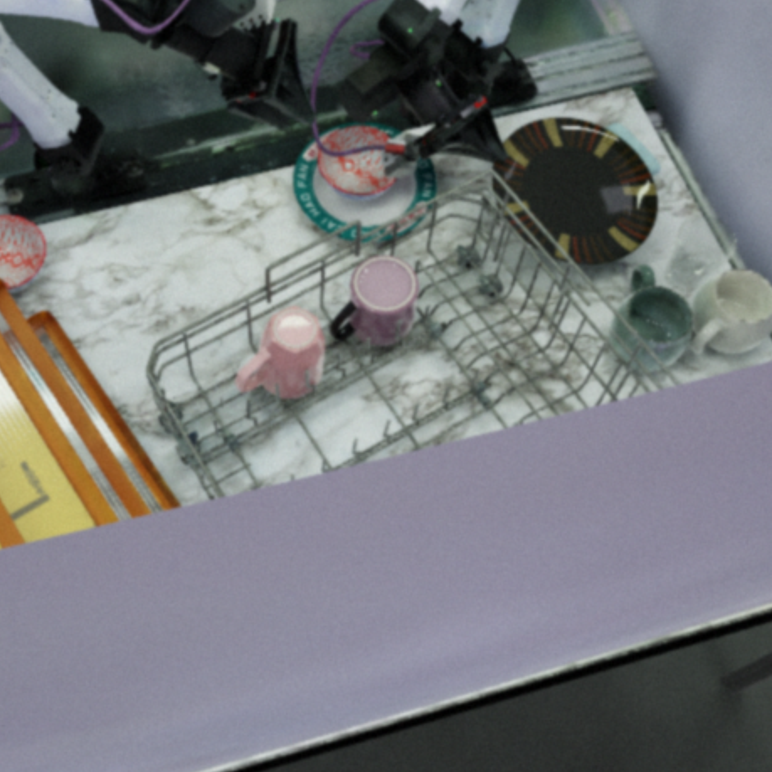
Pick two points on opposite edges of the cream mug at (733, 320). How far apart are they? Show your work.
Physical size ≈ 10.8 cm
Edge pixels: (733, 269), (733, 353)
Apparent size = 353 − 269 = 84 px
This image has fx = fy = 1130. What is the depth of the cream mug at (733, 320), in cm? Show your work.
Depth = focal length × physical size ÷ apparent size = 1130 × 10.8 ÷ 84 = 145.3 cm
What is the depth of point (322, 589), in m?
0.65
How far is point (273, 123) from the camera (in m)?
1.39
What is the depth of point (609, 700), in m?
2.01
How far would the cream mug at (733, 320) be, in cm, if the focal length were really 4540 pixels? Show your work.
Depth = focal length × physical size ÷ apparent size = 4540 × 10.8 ÷ 84 = 583.7 cm
